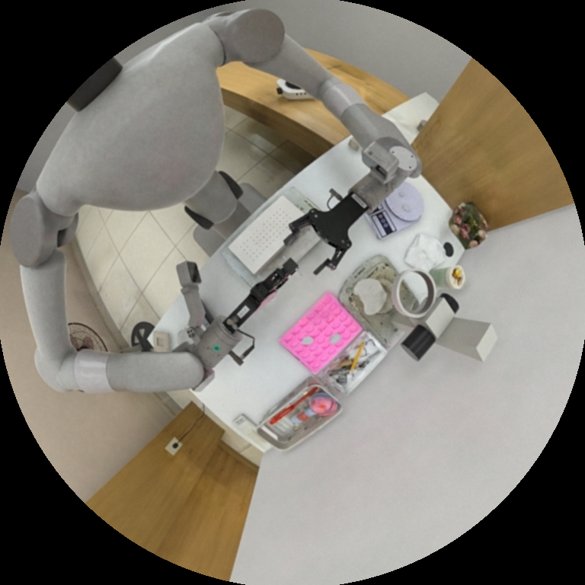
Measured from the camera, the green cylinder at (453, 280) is 437 millimeters away.
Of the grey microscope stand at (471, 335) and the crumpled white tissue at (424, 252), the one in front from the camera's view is the grey microscope stand.
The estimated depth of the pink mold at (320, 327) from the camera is 561 millimeters.
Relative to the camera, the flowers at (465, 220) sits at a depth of 440 millimeters.
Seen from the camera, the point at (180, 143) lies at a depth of 195 millimeters.
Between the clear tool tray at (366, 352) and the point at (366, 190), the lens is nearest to the point at (366, 190).
